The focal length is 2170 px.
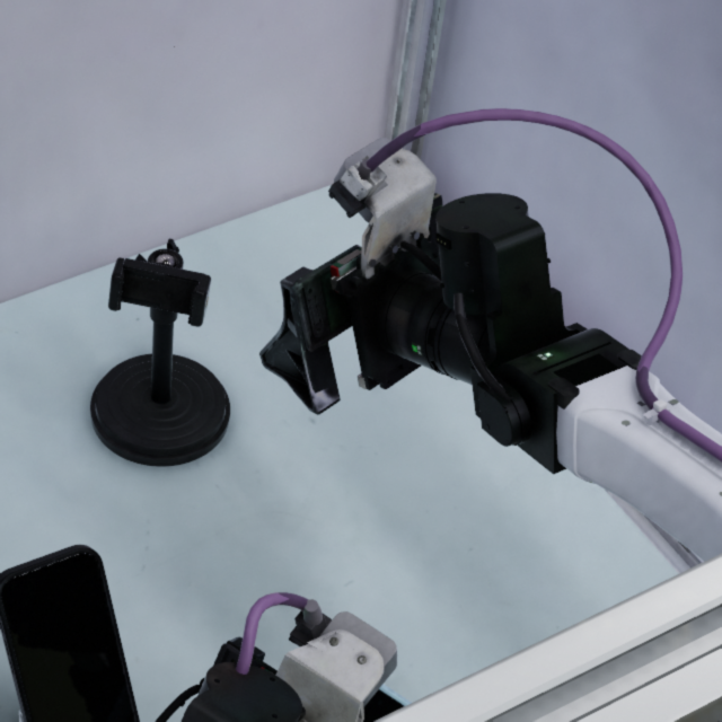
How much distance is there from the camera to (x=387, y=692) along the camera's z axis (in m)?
1.390

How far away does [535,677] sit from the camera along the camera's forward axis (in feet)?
1.434

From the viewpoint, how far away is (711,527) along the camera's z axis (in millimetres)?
1173

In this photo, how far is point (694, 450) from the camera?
1.200 metres

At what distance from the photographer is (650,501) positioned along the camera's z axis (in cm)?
122.1

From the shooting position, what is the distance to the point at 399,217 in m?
1.382

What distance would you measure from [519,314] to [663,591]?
0.861 metres

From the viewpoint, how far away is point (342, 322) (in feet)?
4.629

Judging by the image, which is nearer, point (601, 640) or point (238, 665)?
point (601, 640)

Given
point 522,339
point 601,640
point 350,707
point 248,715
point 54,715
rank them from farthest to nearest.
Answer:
point 54,715, point 522,339, point 350,707, point 248,715, point 601,640

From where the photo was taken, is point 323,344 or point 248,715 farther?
point 323,344

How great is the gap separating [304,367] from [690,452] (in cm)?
30.8

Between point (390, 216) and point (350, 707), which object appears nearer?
point (350, 707)

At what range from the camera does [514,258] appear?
51.05 inches

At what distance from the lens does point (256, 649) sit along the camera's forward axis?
4.318ft

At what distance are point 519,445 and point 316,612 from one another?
168mm

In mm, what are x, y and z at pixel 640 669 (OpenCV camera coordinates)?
(58, 64, 452)

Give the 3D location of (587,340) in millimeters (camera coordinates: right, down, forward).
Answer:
(136, -13, 1304)

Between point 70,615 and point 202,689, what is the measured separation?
0.283 m

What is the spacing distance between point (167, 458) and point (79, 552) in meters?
0.296

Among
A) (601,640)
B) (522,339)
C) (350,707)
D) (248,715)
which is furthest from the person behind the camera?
(522,339)

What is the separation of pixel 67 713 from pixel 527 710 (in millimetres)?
1055

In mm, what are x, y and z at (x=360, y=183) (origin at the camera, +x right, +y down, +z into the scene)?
(0, -110, 1341)
